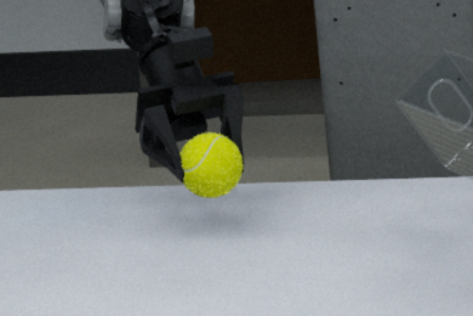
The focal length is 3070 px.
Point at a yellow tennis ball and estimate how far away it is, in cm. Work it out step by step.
Pixel: (207, 163)
Opposite edges: (209, 132), (215, 196)
Apparent span = sqrt((215 - 209)**2 + (196 - 132)**2) = 64 px
True span ~ 6.5 cm
Depth = focal length * true span / apparent span = 3070 * 6.5 / 64 = 311.8 cm
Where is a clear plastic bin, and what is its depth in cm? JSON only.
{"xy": [452, 94], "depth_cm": 295.3}
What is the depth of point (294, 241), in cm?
313.6
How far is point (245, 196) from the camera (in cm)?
327.7
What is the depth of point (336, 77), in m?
3.516
